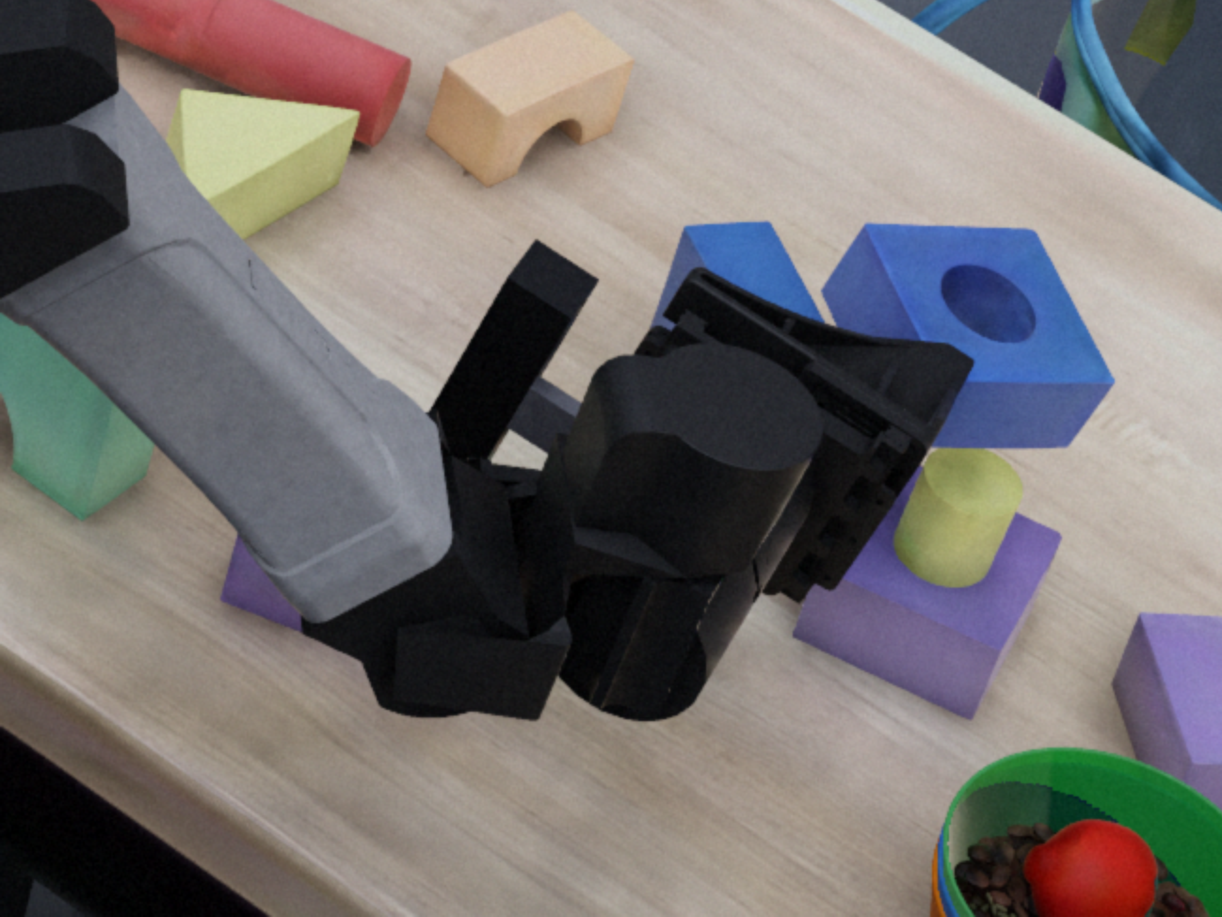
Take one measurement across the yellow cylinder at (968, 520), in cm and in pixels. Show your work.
Actual span ≈ 3.7 cm
Endpoints: (911, 494), (1003, 536)
Span in pixels = √((1003 − 911)² + (536 − 494)²) = 101 px
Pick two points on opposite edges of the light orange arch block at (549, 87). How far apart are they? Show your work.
Actual span ≈ 8.8 cm
Endpoints: (433, 141), (626, 53)
Span in pixels = √((626 − 433)² + (141 − 53)²) = 212 px
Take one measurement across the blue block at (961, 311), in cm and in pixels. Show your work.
Actual span ≈ 10.3 cm
Endpoints: (893, 224), (1067, 447)
Span in pixels = √((1067 − 893)² + (447 − 224)²) = 283 px
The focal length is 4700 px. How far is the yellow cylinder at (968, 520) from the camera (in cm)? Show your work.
Distance = focal length × actual span ÷ span in pixels = 4700 × 3.7 ÷ 101 = 172.2 cm
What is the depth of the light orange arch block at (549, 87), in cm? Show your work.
Distance = focal length × actual span ÷ span in pixels = 4700 × 8.8 ÷ 212 = 195.1 cm
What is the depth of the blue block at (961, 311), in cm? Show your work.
Distance = focal length × actual span ÷ span in pixels = 4700 × 10.3 ÷ 283 = 171.1 cm
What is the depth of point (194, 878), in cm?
167.3
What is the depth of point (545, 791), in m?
1.665
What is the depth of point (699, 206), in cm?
193.6
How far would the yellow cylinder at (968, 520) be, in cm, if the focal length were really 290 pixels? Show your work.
Distance = focal length × actual span ÷ span in pixels = 290 × 3.7 ÷ 101 = 10.6 cm
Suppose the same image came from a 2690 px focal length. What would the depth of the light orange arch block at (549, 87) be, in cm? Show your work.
Distance = focal length × actual span ÷ span in pixels = 2690 × 8.8 ÷ 212 = 111.7 cm
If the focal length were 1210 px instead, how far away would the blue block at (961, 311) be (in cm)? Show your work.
Distance = focal length × actual span ÷ span in pixels = 1210 × 10.3 ÷ 283 = 44.0 cm
